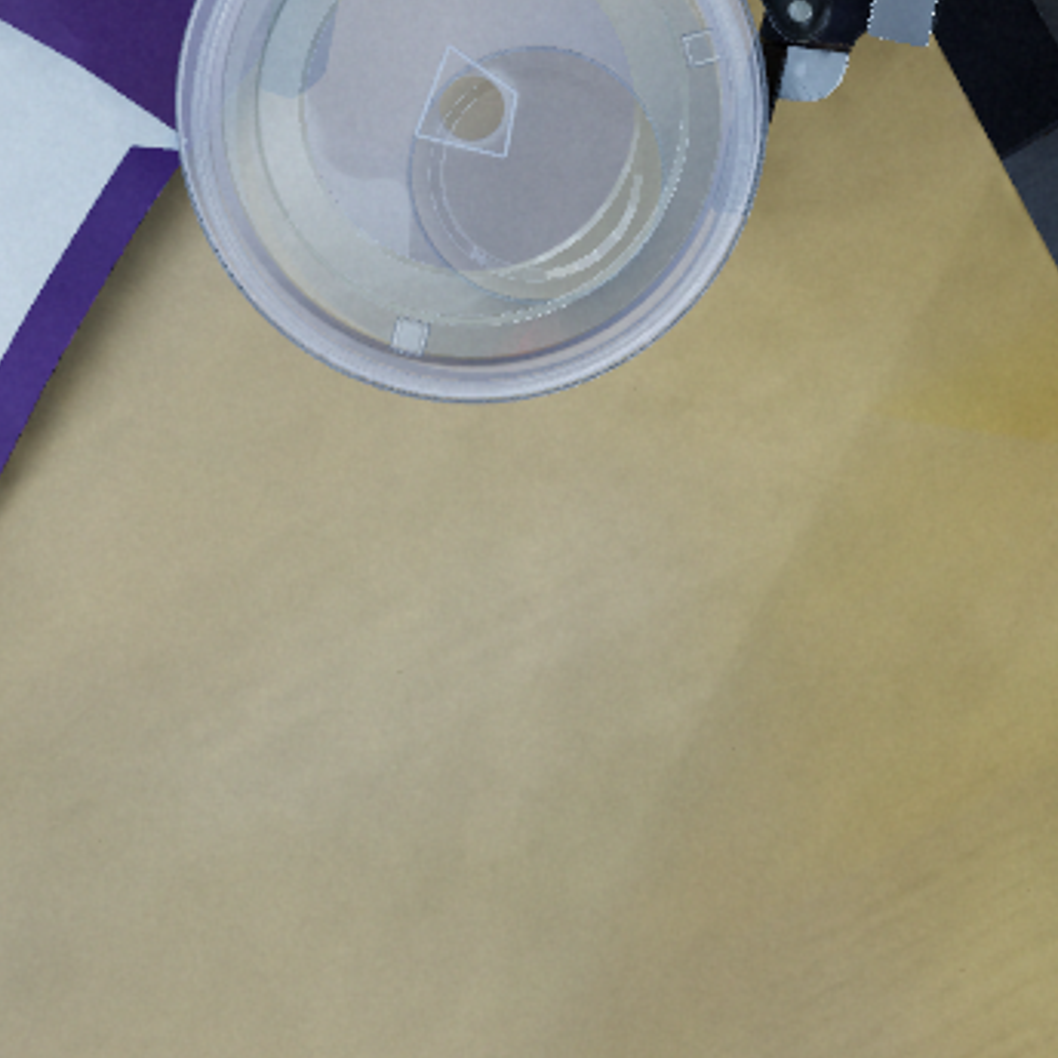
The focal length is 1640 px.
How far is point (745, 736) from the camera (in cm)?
40.2
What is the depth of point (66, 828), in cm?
39.6
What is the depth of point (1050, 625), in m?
0.405
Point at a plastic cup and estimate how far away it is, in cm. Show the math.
Pixel: (610, 232)
Edge pixels: (176, 109), (768, 109)
Size in pixels = 768 − 176 = 592 px
Physical size ≈ 10.0 cm
Depth = focal length × physical size / size in pixels = 1640 × 10.0 / 592 = 27.7 cm
